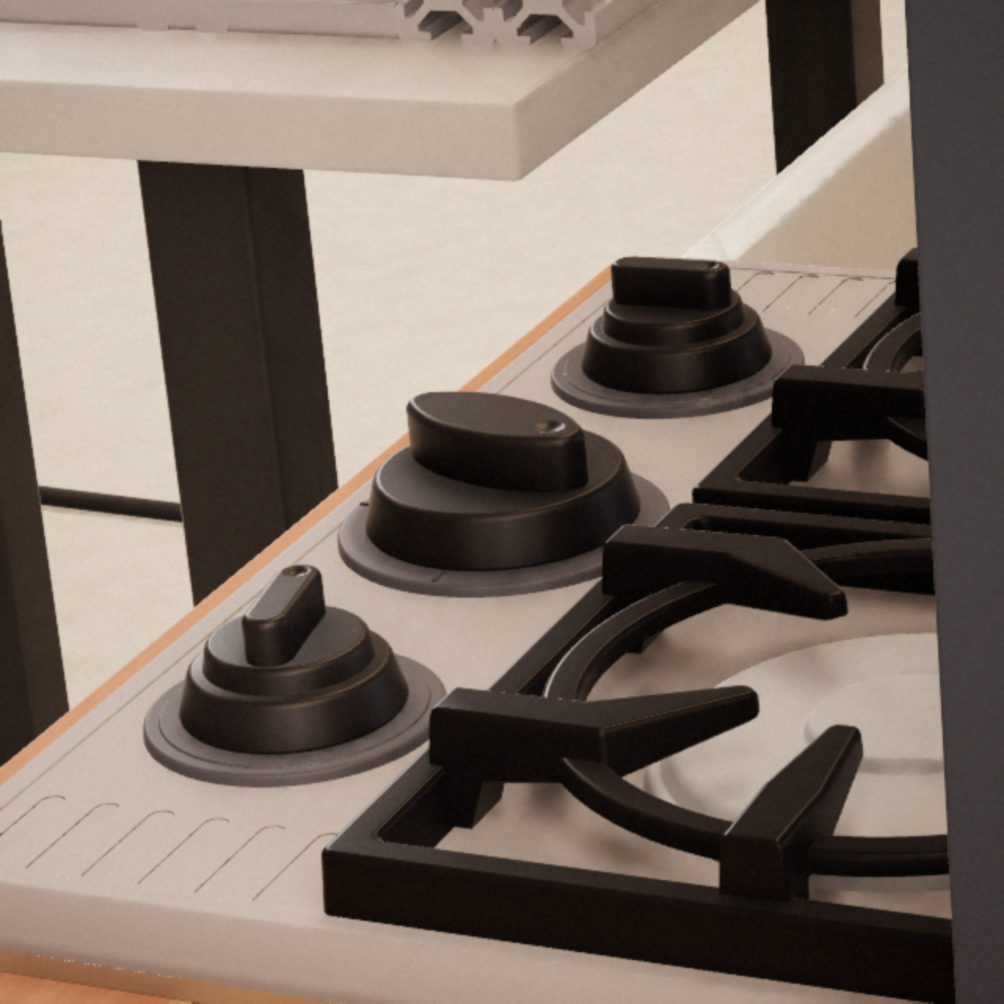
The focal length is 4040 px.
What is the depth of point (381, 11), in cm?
111.2
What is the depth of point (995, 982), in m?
0.504
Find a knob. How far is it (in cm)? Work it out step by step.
Pixel: (280, 667)
Endpoints: (225, 749), (362, 619)
Apparent span = √((362 - 225)² + (749 - 619)²) = 189 px
Physical span ≈ 3.1 cm
Distance from the camera = focal length · physical span / apparent span = 4040 · 3.1 / 189 = 66.3 cm
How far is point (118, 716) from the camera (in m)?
0.655
